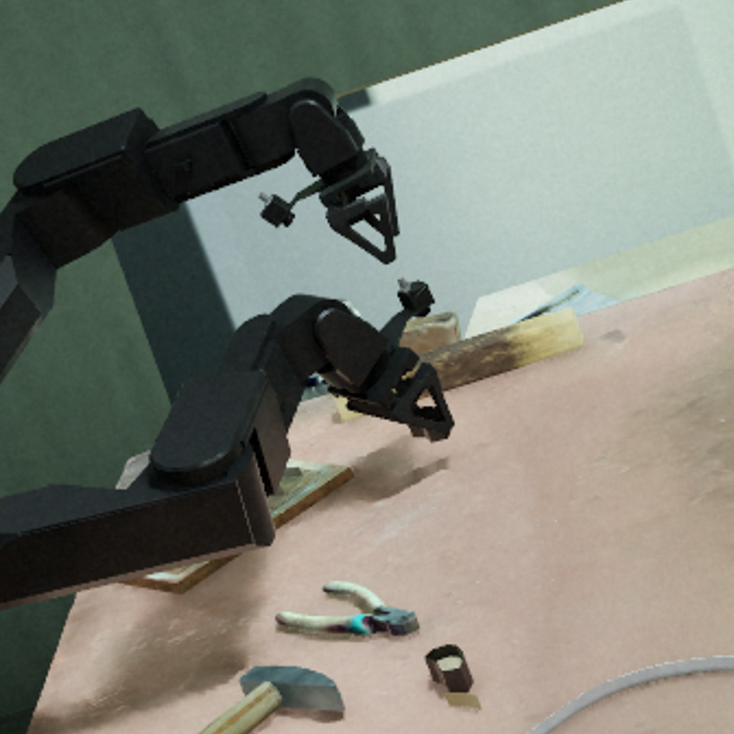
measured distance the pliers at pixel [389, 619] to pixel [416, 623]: 0.1 feet
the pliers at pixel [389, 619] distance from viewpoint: 7.5 feet
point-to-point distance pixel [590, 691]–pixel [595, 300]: 3.4 feet
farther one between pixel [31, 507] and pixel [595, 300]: Pixel [595, 300]
